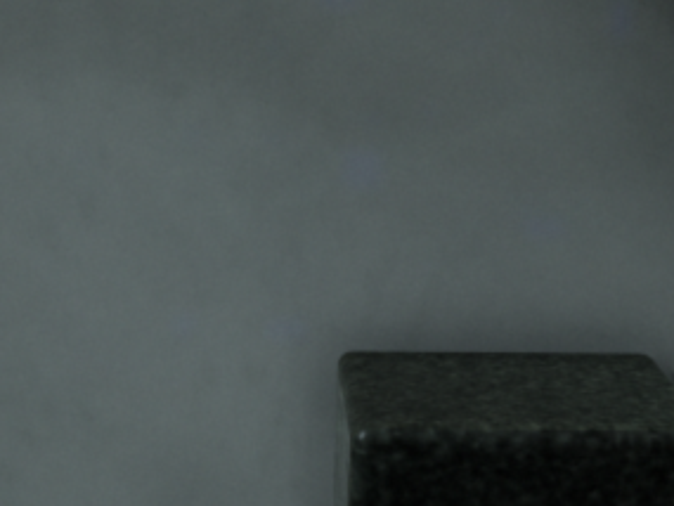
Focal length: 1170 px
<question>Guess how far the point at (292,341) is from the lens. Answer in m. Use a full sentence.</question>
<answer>Looking through the camera, the point at (292,341) is about 0.184 m away.</answer>
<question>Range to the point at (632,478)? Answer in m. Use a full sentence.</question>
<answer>The camera sees the point at (632,478) at a depth of 0.159 m.</answer>
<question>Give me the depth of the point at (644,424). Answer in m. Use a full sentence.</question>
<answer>In this image, the depth of the point at (644,424) is roughly 0.159 m.</answer>
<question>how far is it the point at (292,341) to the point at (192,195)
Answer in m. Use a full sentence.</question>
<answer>As the crow flies, the point at (292,341) to the point at (192,195) is 0.028 m.</answer>
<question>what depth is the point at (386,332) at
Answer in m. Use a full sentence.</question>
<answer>The distance from the camera to the point at (386,332) is 0.185 m.</answer>
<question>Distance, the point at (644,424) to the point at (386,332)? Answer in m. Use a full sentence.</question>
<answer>The point at (644,424) and the point at (386,332) sit about 0.043 m from each other.</answer>
